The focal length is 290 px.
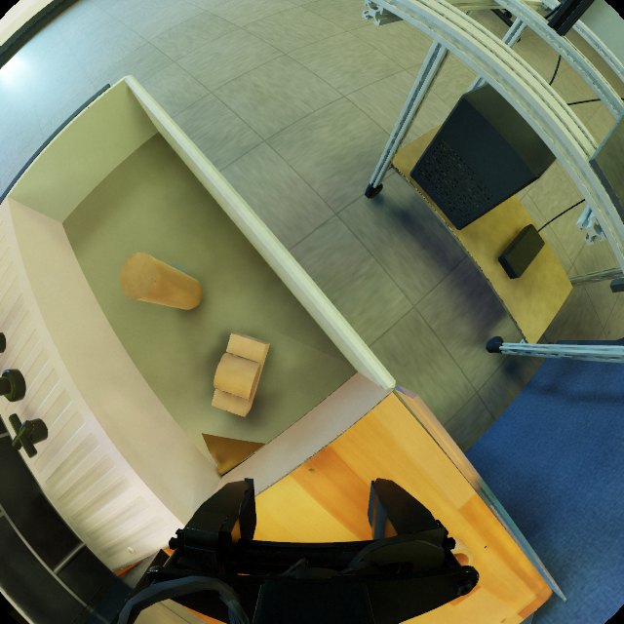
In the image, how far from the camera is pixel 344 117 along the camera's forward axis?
0.743 metres

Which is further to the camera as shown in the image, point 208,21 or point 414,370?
point 208,21

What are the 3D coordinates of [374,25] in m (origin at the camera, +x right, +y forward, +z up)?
(0.260, 0.789, 1.184)

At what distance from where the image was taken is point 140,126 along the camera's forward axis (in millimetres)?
234

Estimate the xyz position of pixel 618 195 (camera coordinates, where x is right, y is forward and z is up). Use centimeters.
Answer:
(19.4, 10.3, 7.4)

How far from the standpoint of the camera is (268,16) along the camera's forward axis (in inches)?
30.61

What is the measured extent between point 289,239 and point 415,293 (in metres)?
0.346

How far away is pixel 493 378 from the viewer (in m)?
0.705

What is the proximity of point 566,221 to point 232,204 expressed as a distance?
117.1 cm

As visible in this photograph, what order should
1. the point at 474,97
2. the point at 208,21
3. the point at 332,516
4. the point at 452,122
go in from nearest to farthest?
the point at 332,516
the point at 474,97
the point at 452,122
the point at 208,21

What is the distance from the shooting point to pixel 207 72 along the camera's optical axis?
2.441 feet

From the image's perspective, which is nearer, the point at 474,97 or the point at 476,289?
the point at 474,97

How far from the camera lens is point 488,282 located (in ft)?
1.804

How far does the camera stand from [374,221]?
0.722m

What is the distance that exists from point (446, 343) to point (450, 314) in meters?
0.078

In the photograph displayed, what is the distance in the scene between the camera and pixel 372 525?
0.102 m

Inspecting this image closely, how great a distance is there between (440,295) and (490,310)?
0.559 ft
